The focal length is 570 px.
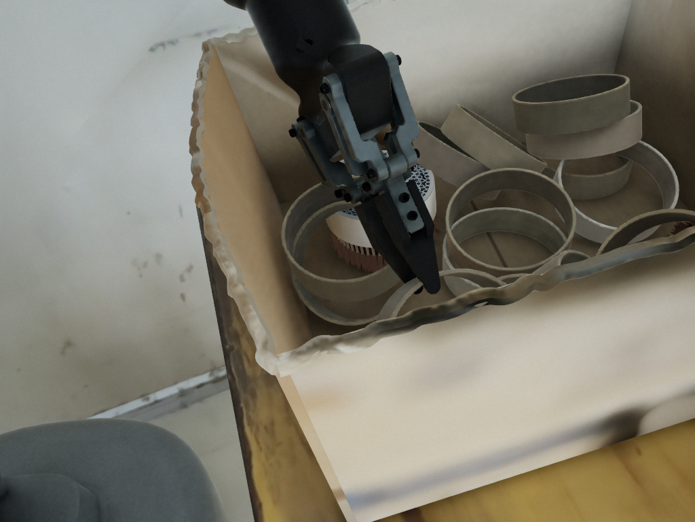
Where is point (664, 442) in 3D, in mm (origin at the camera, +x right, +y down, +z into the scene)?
(189, 108, 341)

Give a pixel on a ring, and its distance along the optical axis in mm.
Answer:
(465, 228), 464 mm

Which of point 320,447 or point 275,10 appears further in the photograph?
point 275,10

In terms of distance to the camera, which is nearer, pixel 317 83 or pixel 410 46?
pixel 317 83

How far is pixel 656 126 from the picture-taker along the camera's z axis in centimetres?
48.8

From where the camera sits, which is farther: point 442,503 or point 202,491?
point 202,491

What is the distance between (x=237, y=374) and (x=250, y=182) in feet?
0.45

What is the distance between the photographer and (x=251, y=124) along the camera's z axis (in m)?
0.46

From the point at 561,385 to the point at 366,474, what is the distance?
10.3 centimetres

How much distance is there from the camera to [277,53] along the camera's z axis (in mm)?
291

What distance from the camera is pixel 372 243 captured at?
330 millimetres

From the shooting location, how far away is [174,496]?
898mm

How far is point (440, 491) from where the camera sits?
1.062 ft

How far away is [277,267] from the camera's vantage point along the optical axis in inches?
15.20

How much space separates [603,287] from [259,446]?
24.0 centimetres

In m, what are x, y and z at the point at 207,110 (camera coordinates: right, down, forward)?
(-0.087, -0.093, 0.355)

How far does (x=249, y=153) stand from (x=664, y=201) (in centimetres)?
33.2

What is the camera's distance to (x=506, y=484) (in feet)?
1.10
